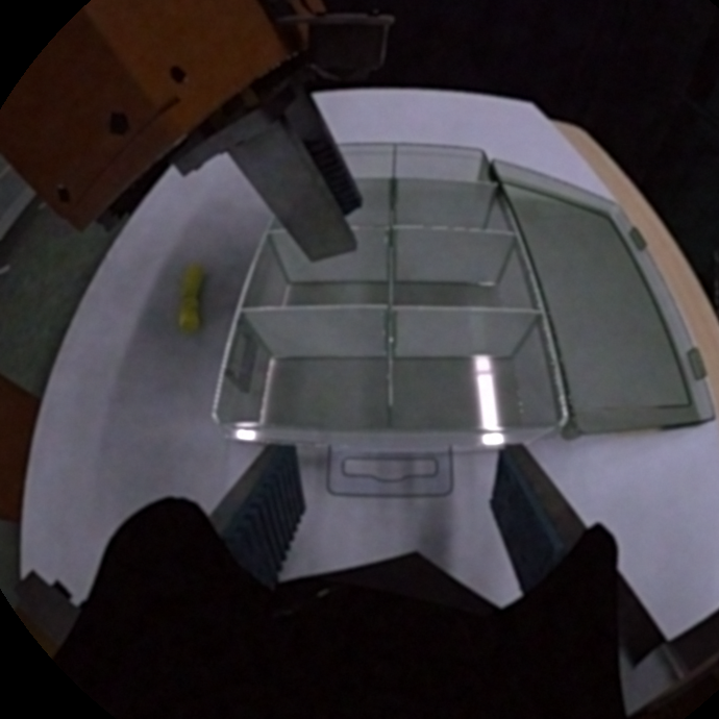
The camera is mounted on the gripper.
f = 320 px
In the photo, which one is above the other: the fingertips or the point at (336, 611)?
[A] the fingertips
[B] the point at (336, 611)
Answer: A
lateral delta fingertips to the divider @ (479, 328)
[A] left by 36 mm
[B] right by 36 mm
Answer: B
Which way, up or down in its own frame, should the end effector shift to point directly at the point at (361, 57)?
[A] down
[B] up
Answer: B
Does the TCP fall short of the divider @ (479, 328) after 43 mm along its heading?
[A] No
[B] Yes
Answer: B
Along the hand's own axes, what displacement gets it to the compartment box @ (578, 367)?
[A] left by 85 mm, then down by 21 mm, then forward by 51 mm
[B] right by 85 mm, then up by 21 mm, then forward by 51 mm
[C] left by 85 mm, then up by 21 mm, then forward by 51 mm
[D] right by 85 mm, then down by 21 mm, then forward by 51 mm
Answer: B
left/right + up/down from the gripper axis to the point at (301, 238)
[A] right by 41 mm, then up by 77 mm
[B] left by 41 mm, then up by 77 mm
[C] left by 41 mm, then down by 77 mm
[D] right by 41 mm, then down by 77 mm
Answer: B
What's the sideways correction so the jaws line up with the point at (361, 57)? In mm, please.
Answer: Left by 11 mm
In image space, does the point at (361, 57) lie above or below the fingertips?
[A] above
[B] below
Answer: A
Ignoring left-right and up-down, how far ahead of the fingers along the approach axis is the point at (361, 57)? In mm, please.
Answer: 7 mm
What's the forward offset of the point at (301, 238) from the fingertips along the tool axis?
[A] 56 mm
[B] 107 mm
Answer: A
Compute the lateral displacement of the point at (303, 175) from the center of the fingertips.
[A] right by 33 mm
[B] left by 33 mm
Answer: B
